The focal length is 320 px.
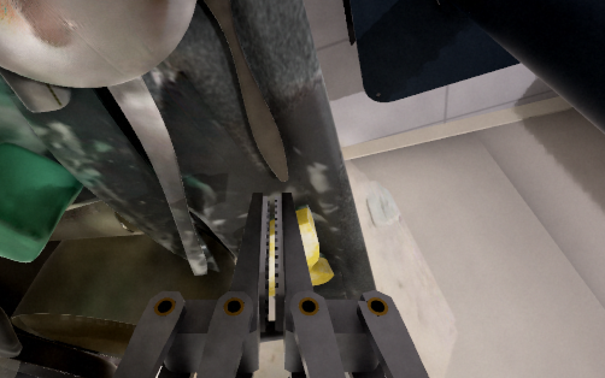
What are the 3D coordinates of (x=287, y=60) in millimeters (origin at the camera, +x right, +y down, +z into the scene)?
(-7, -54, 132)

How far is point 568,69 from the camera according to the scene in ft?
1.38

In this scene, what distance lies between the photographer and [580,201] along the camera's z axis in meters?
1.01

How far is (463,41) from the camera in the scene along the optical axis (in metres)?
0.78

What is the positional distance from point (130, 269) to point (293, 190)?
15.3cm

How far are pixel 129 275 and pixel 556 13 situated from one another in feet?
1.90

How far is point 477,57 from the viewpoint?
81.8 centimetres

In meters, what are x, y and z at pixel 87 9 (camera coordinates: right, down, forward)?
(-0.057, -0.048, 0.078)

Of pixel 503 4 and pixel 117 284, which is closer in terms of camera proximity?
pixel 117 284

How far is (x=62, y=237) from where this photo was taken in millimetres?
242

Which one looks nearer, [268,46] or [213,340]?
[213,340]

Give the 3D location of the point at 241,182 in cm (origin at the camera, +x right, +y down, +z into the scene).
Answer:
(-3.9, -0.4, 19.4)

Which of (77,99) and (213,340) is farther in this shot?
(77,99)

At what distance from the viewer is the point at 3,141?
150 mm

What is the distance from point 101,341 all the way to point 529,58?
2.188 ft

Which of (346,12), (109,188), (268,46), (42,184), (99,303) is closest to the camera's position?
(268,46)

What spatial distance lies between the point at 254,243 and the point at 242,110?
0.07 meters

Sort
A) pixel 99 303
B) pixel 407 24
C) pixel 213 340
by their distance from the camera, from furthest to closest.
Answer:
pixel 407 24 → pixel 99 303 → pixel 213 340

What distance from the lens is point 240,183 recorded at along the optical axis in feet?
0.64

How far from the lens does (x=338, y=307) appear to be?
0.327 ft

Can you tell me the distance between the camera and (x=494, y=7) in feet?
1.74

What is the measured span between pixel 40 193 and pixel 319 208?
0.16 meters
